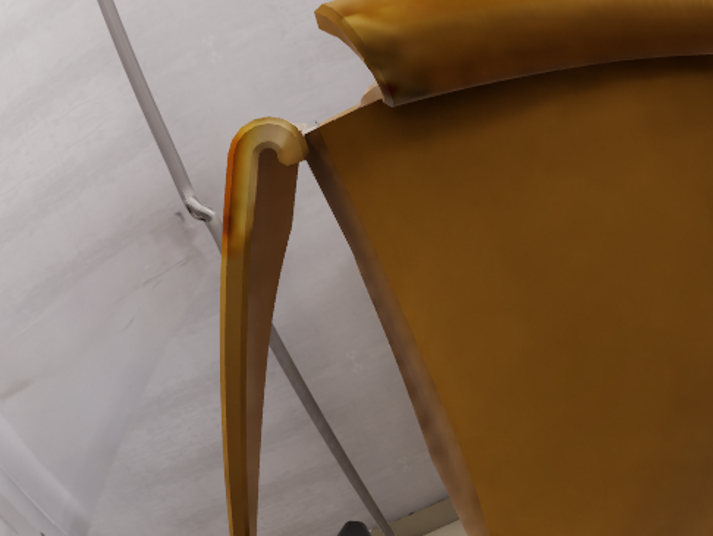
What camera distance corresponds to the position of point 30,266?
2.321ft

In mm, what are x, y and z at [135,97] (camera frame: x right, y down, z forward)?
(-373, -297, 669)

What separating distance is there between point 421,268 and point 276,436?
92.7 centimetres

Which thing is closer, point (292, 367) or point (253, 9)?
point (253, 9)

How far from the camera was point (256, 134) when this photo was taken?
64mm

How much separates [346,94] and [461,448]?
0.731 metres

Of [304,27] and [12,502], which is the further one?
[12,502]

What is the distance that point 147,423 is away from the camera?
33.21 inches

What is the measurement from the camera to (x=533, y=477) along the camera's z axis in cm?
8.7

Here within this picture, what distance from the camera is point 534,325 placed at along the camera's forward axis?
7.7 cm

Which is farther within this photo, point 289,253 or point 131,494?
point 131,494

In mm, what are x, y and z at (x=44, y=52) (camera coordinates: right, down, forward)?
(-549, -398, 605)

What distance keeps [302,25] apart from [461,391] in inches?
29.66

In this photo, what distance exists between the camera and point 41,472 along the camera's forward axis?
0.830 meters

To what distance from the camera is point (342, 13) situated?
51 millimetres

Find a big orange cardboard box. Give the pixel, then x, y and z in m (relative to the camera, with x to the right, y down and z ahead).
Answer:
(574, 153), at (0.035, -0.019, 0.066)

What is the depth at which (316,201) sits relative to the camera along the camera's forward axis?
30.73 inches

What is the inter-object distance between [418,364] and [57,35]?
0.866 m
